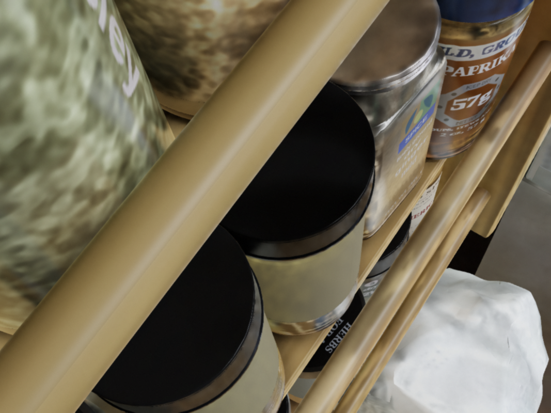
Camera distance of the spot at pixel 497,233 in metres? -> ~0.816 m
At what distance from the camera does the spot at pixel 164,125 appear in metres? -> ~0.102 m
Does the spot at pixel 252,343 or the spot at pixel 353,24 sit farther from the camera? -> The spot at pixel 252,343
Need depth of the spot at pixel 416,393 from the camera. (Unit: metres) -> ~0.376 m
